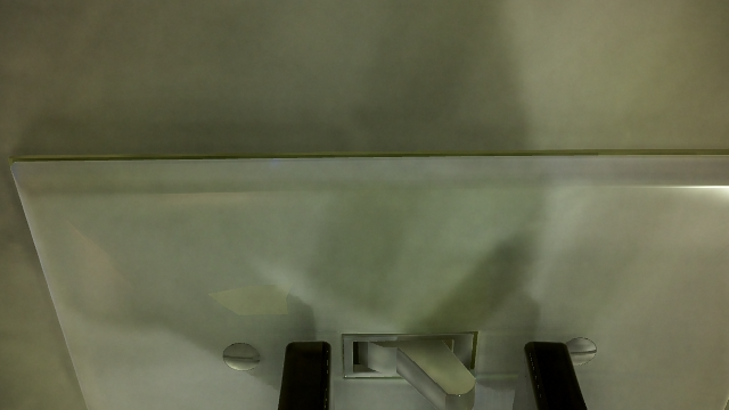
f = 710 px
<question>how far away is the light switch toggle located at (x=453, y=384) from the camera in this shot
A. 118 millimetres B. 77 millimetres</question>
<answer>A</answer>
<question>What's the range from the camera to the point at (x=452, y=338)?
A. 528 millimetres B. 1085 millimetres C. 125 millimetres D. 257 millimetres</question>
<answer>C</answer>
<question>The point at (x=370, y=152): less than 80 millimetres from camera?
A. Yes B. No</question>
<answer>B</answer>
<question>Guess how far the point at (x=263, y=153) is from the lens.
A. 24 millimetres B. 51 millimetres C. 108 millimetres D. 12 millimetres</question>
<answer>C</answer>
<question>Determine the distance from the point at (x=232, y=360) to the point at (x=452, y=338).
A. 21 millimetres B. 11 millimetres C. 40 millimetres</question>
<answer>C</answer>
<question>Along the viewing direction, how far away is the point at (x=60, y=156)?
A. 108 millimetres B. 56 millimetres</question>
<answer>A</answer>
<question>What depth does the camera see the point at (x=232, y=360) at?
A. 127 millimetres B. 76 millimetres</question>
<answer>A</answer>
